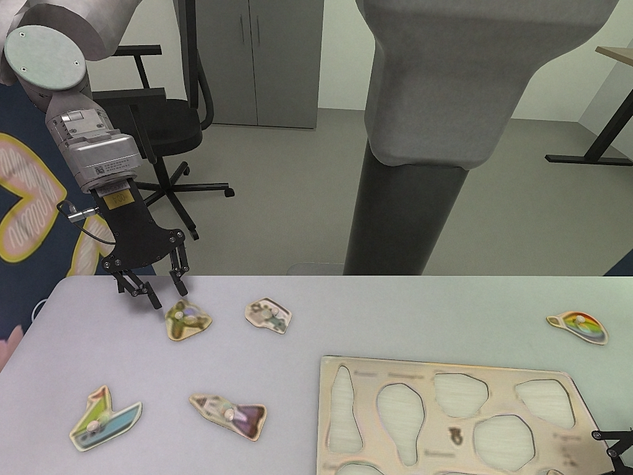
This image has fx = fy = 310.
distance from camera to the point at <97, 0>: 341 mm
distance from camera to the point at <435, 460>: 296 mm
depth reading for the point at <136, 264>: 350 mm
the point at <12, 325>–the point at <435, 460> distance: 463 mm
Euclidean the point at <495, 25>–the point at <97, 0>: 421 mm
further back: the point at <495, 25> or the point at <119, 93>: The point at <119, 93>
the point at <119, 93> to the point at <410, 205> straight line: 1058 mm
